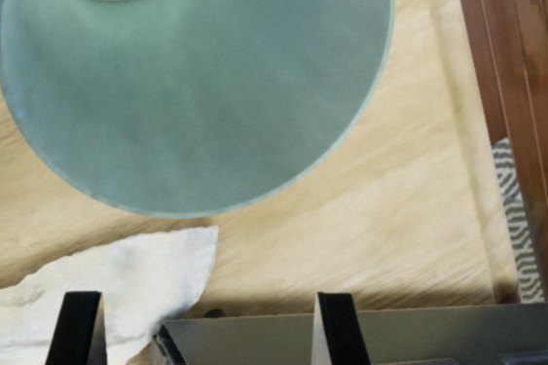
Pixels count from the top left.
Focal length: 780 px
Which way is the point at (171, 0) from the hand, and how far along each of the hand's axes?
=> left: 13 mm, up: 29 mm and forward: 143 mm
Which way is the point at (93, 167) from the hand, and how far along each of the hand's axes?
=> left: 27 mm, up: 17 mm and forward: 36 mm
